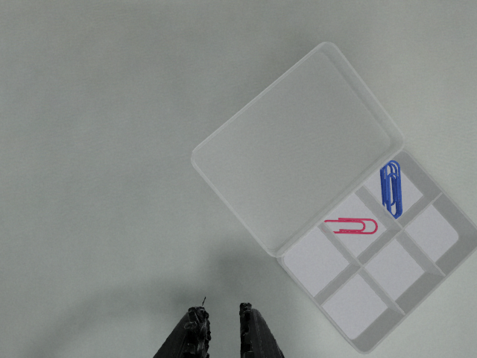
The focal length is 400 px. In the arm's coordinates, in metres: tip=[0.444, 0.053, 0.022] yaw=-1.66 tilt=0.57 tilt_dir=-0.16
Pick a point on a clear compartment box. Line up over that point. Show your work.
Clear compartment box: at (328, 153)
Spot straight below the gripper: (222, 280)
Gap right in the image ≈ 0.049 m
Gap up in the image ≈ 0.060 m
Image right, in the arm's axes = (cos(yaw), sin(yaw)) = (cos(-1.66), sin(-1.66)) = (-0.089, -0.996)
Image up, in the arm's axes = (-sin(yaw), cos(yaw)) = (0.996, -0.089)
Move = gap right · image right + gap up · image up = 0.049 · (-0.089, -0.996) + 0.060 · (0.996, -0.089) = (0.055, -0.054) m
Target = tip + move = (0.444, 0.053) + (0.055, -0.054) = (0.499, -0.001) m
Length of the move = √(0.055² + (-0.054)²) = 0.077 m
Lined up already (within 0.02 m)? 0.077 ≥ 0.02, so no
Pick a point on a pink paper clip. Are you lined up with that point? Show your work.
Pink paper clip: at (368, 233)
Spot straight below the gripper: (222, 280)
Gap right in the image ≈ 0.071 m
Gap up in the image ≈ 0.022 m
Image right, in the arm's axes = (cos(yaw), sin(yaw)) = (cos(-1.66), sin(-1.66)) = (-0.089, -0.996)
Image up, in the arm's axes = (-sin(yaw), cos(yaw)) = (0.996, -0.089)
Move = gap right · image right + gap up · image up = 0.071 · (-0.089, -0.996) + 0.022 · (0.996, -0.089) = (0.016, -0.073) m
Target = tip + move = (0.444, 0.053) + (0.016, -0.073) = (0.460, -0.020) m
Length of the move = √(0.016² + (-0.073)²) = 0.075 m
Lined up (within 0.02 m)? 0.075 ≥ 0.02, so no
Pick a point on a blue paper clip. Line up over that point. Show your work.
Blue paper clip: at (387, 179)
Spot straight below the gripper: (222, 280)
Gap right in the image ≈ 0.079 m
Gap up in the image ≈ 0.048 m
Image right, in the arm's axes = (cos(yaw), sin(yaw)) = (cos(-1.66), sin(-1.66)) = (-0.089, -0.996)
Image up, in the arm's axes = (-sin(yaw), cos(yaw)) = (0.996, -0.089)
Move = gap right · image right + gap up · image up = 0.079 · (-0.089, -0.996) + 0.048 · (0.996, -0.089) = (0.041, -0.083) m
Target = tip + move = (0.444, 0.053) + (0.041, -0.083) = (0.485, -0.030) m
Length of the move = √(0.041² + (-0.083)²) = 0.093 m
Lined up already (within 0.02 m)? 0.093 ≥ 0.02, so no
